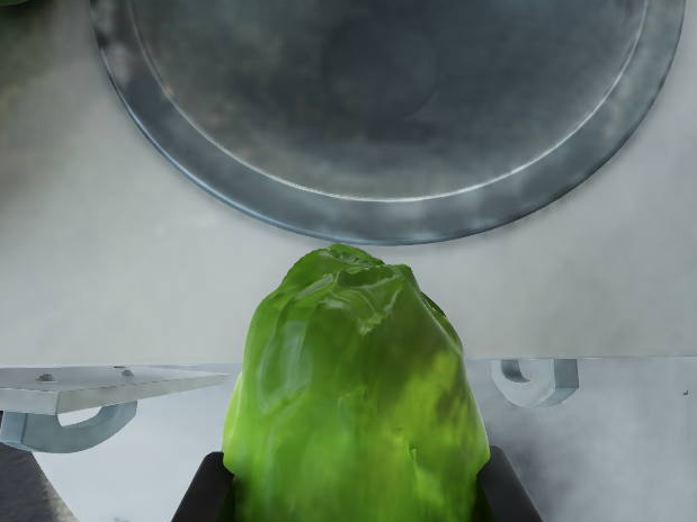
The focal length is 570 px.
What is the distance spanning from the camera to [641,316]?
5.40 inches

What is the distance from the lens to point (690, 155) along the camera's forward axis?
0.143 metres

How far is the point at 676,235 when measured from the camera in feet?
0.459

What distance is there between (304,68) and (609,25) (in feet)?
0.353

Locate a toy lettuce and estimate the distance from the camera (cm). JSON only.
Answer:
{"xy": [301, 443], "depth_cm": 7.3}

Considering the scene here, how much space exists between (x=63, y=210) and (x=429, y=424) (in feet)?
0.378

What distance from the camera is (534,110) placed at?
0.185 m

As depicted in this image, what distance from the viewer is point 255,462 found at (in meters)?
0.078

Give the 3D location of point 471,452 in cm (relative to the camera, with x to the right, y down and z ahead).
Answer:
(1.7, 2.6, 7.9)

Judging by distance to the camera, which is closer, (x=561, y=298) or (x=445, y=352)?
(x=445, y=352)

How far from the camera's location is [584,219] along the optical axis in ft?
0.464

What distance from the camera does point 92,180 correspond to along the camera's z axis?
0.147m

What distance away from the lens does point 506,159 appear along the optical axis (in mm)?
177

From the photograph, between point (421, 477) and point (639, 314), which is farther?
point (639, 314)

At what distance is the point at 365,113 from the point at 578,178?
9.6 centimetres

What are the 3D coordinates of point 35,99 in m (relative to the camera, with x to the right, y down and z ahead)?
(-0.084, -0.043, 0.152)

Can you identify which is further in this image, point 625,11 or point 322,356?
point 625,11

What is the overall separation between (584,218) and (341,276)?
8.7 cm
